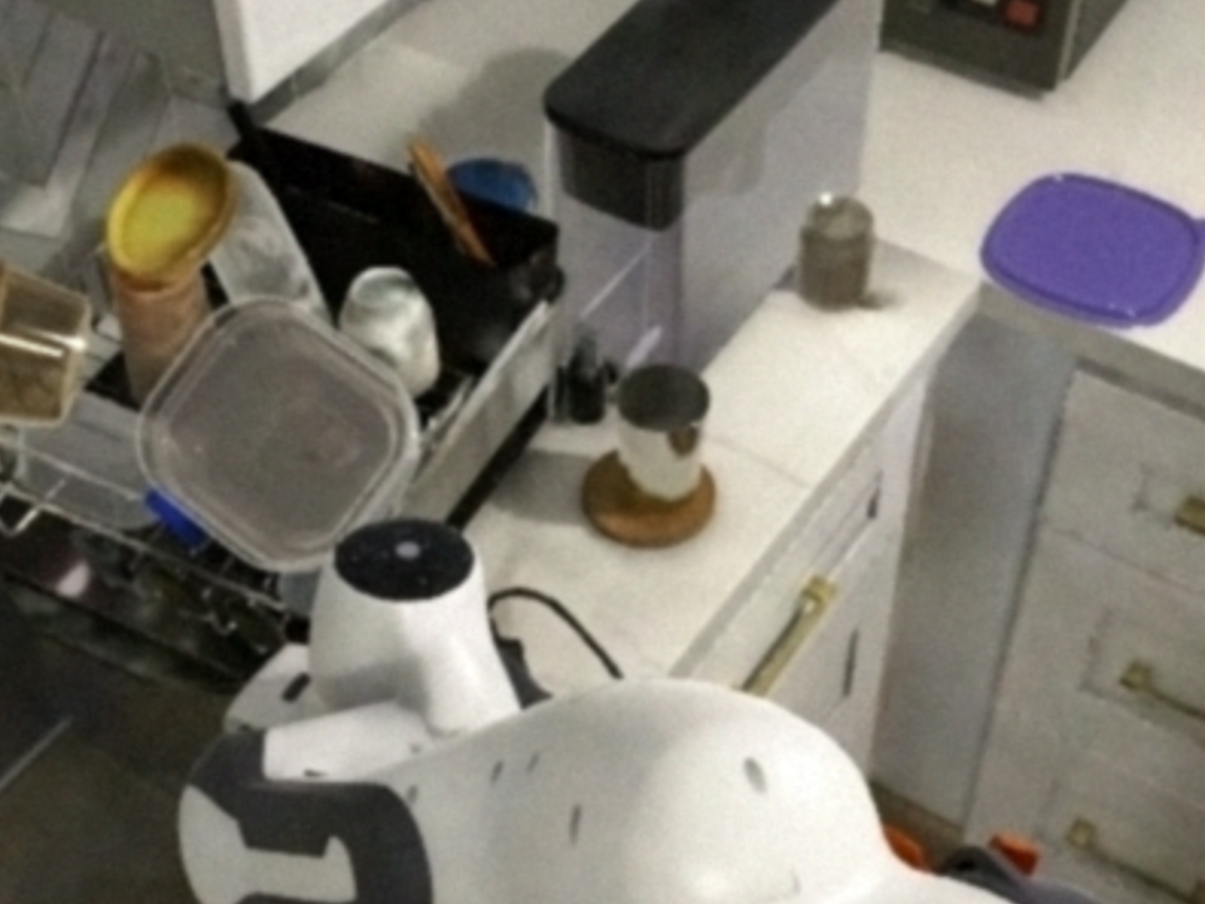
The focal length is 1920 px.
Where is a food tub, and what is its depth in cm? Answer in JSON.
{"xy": [247, 464], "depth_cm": 121.1}
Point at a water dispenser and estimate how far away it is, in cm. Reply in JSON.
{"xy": [634, 89], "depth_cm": 135.2}
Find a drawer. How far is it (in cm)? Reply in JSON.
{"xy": [1166, 646], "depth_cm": 175.5}
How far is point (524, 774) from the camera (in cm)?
65.8
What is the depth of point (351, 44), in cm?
181.1
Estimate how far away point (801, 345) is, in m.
1.543
